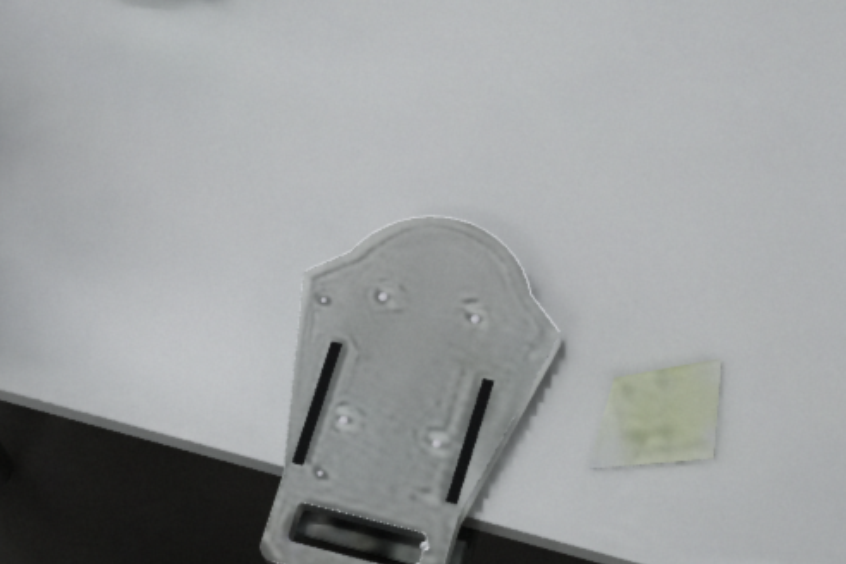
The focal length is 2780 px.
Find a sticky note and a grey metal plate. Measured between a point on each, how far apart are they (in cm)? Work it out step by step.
Sticky note: at (655, 425), depth ≈ 198.5 cm
Grey metal plate: at (415, 317), depth ≈ 200.6 cm
Offset across the image ≈ 18.9 cm
Depth offset = 200.6 - 198.5 = 2.1 cm
Straight-line distance = √(offset across the image² + depth offset²) = √(18.9² + 2.1²) = 19.0 cm
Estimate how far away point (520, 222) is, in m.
2.048
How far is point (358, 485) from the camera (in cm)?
196.4
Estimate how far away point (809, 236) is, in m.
2.032
